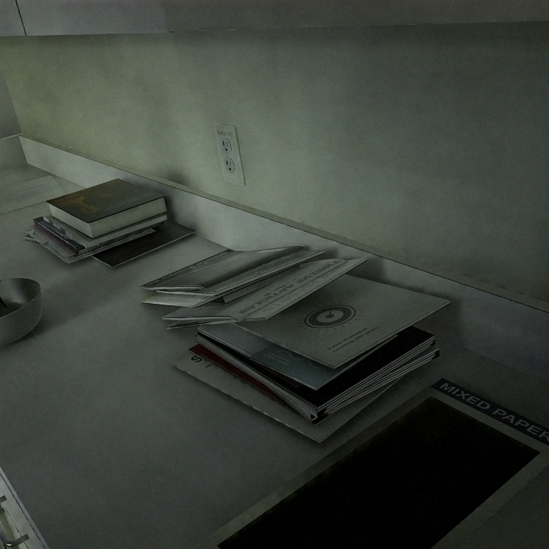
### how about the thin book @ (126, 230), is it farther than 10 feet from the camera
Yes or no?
No

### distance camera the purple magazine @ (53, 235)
Approx. 4.9 feet

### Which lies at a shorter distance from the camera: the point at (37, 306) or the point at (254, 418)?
The point at (254, 418)

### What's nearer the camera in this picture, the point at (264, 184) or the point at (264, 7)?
The point at (264, 7)

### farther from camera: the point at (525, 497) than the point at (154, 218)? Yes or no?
No

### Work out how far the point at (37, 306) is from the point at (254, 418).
Approx. 1.6 feet

